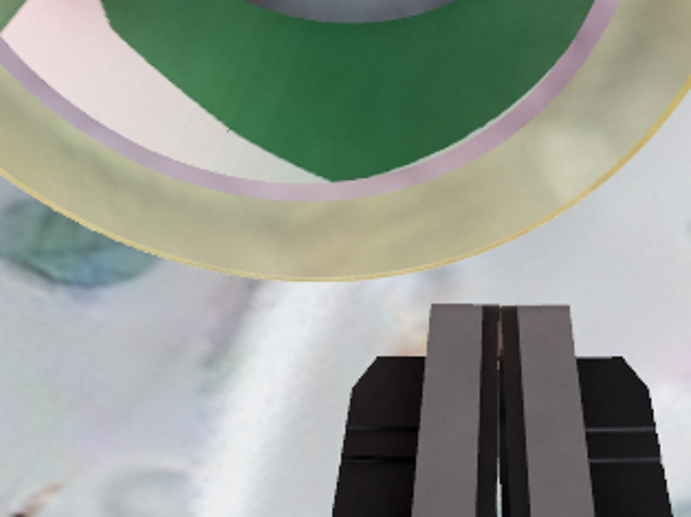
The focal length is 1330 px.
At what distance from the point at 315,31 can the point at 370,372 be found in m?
0.086

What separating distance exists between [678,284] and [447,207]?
73 mm

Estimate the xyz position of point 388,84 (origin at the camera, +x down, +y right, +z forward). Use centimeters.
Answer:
(-2.3, 0.6, 18.1)

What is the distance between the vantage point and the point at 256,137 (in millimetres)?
171

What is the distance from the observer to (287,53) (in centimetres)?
19.1

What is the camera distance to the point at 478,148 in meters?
0.156

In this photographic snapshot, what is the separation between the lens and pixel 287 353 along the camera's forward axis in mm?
238

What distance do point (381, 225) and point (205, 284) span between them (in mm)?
74

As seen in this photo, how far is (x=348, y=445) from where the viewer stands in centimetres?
11.6

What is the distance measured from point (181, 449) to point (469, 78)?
0.370 ft

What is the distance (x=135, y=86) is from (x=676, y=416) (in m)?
0.118

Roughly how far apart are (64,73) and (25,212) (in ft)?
0.230

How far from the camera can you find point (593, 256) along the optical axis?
0.717 ft

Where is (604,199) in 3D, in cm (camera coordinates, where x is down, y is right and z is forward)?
(-1.0, 4.2, 21.2)

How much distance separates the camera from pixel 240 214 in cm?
16.5

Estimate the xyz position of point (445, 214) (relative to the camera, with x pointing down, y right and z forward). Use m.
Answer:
(-0.005, 0.012, 0.162)

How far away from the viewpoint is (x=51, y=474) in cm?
26.2

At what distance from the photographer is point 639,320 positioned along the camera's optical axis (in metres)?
0.224
